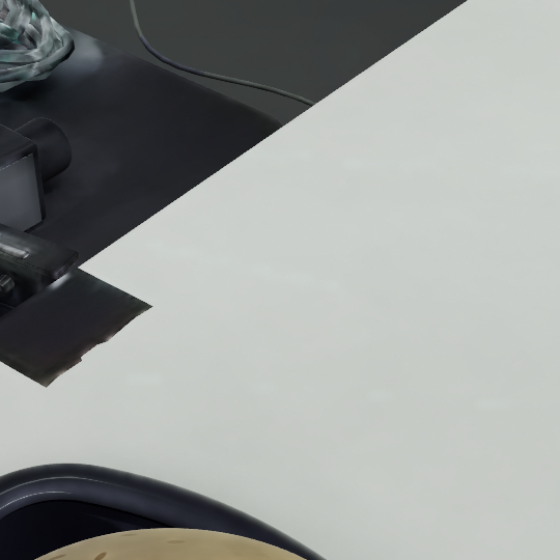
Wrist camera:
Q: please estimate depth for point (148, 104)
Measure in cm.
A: 61.1 cm
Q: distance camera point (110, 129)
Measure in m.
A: 0.594 m
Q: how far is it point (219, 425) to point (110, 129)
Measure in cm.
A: 23.7 cm
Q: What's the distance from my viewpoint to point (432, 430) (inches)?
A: 15.5 in
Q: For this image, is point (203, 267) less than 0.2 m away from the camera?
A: no
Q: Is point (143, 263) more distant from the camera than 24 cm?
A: yes
